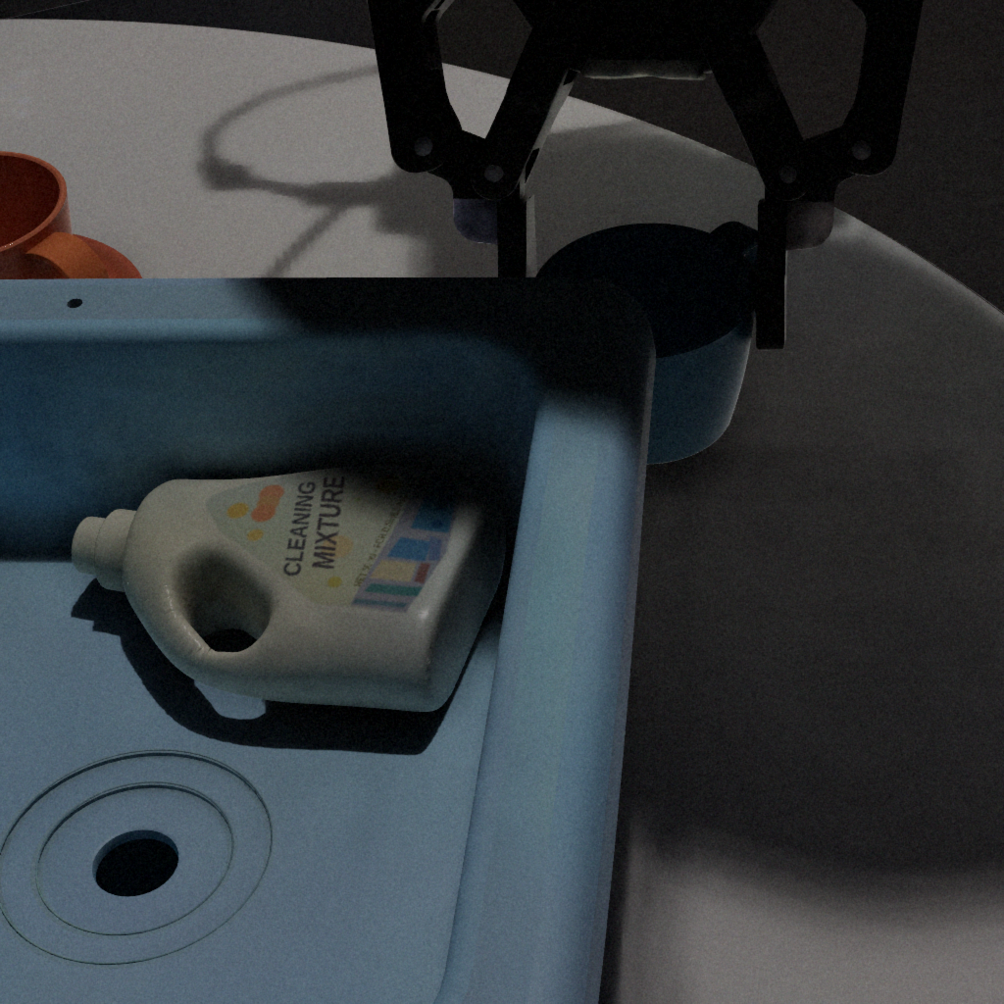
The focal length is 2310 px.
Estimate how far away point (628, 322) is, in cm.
51.7
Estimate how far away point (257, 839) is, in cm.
49.2
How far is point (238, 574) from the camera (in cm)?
51.6
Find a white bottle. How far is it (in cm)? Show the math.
Location: (385, 569)
Endpoints: (73, 565), (494, 595)
Size in pixels = sqrt((494 - 73)**2 + (595 - 565)**2) = 422 px
True size ~ 9.9 cm
Distance = focal length * true size / size in pixels = 2310 * 9.9 / 422 = 54.2 cm
